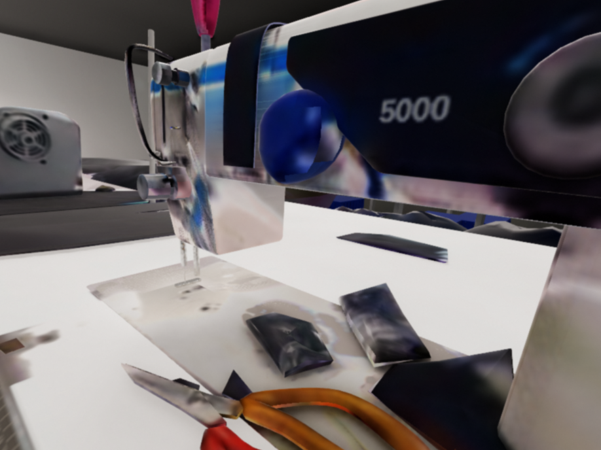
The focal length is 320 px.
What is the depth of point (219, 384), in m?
0.221
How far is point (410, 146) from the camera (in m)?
0.134
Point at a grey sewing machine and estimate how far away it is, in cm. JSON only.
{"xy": [27, 155], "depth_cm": 76.4}
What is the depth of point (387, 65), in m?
0.134
